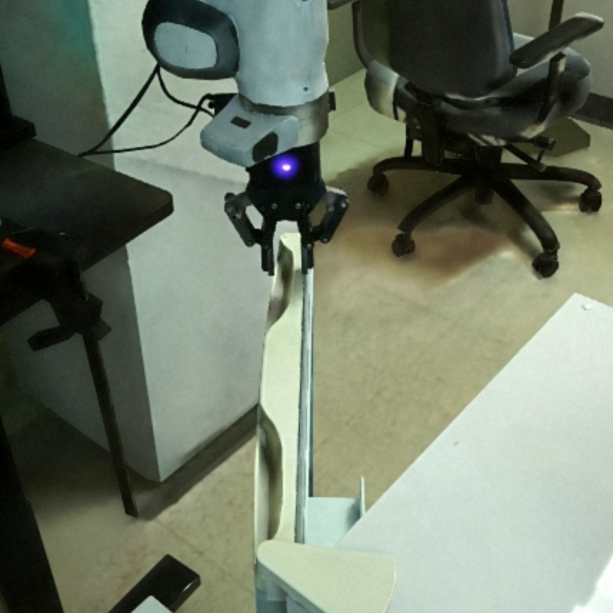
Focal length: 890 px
[request] what's the real distance the surface at (239, 243) to the office chair at (462, 75)
[reply] 65 cm.
[request] Which one is more in the foreground, the office chair at (462, 75) or the surface at (112, 445)?
[reply] The surface at (112, 445).
[request] Can you tell how far the surface at (320, 400) is from the camera?
[reply] 204 cm.
